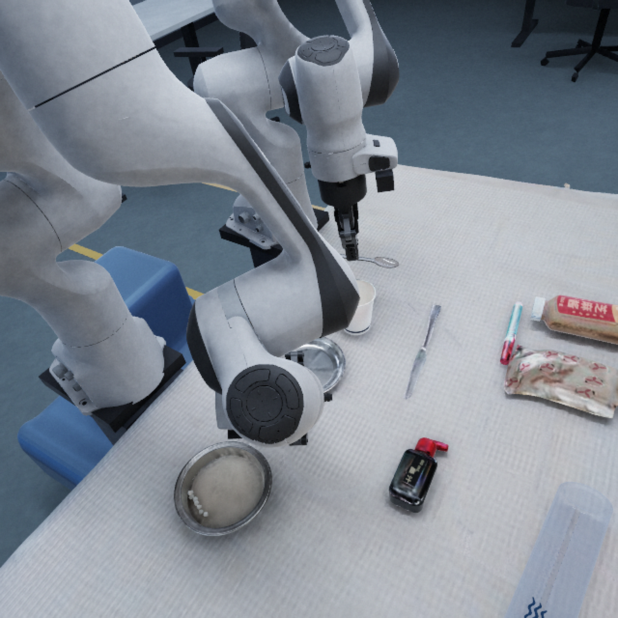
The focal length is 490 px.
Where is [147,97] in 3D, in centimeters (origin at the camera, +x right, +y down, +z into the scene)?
(-11.9, -15.5, 35.8)

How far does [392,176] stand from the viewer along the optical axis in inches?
28.06

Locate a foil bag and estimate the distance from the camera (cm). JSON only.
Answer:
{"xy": [589, 391], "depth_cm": 72.0}

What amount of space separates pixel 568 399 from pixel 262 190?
0.575m

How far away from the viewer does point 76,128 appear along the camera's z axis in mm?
352

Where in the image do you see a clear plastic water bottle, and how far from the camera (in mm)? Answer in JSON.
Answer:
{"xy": [575, 514], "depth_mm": 574}

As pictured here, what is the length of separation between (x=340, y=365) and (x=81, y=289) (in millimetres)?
426

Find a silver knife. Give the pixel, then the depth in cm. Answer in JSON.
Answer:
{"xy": [434, 309], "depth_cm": 91.7}

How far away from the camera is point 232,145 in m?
0.400

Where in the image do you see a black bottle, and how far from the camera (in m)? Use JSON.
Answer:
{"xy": [413, 485], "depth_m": 0.653}

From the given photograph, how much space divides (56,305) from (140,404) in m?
0.245

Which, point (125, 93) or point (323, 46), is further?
point (323, 46)

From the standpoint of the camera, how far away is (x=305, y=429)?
45.3 centimetres

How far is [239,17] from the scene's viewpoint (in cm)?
85.4

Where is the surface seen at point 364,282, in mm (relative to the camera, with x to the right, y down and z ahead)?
(100, -48, 882)

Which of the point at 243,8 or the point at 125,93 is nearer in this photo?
the point at 125,93

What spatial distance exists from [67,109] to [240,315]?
0.725 feet

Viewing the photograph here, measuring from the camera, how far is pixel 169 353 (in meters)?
0.888

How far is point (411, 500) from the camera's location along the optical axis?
640 mm

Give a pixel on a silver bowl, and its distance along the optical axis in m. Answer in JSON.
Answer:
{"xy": [225, 486], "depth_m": 0.694}

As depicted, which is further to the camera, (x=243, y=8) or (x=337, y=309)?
(x=243, y=8)

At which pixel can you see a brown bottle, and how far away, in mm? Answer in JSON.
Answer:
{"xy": [597, 316], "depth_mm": 792}

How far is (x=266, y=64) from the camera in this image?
86.3 centimetres
